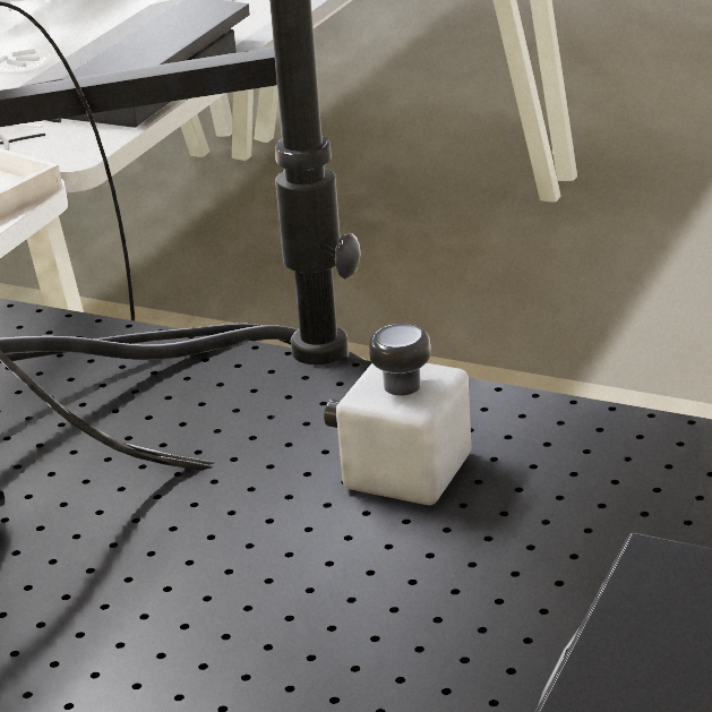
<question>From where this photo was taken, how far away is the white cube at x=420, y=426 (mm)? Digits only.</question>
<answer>1151</answer>
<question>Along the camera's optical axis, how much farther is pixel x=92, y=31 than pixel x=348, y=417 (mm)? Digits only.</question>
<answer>1111</answer>
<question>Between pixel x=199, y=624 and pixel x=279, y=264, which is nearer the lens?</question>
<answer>pixel x=199, y=624</answer>
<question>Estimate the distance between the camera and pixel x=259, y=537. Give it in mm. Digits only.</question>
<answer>1172</answer>
